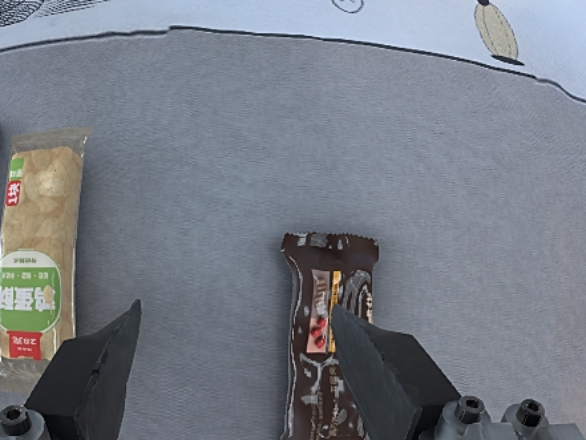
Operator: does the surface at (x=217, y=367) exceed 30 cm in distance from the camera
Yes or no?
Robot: no
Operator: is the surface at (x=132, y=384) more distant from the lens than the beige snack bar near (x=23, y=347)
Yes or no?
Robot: yes
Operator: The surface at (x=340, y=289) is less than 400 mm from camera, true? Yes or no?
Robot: yes
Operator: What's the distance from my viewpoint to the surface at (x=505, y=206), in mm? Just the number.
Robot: 239
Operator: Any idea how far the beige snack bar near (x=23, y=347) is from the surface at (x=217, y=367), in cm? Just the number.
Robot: 9.8
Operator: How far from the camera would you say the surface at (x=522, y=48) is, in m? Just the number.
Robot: 0.288
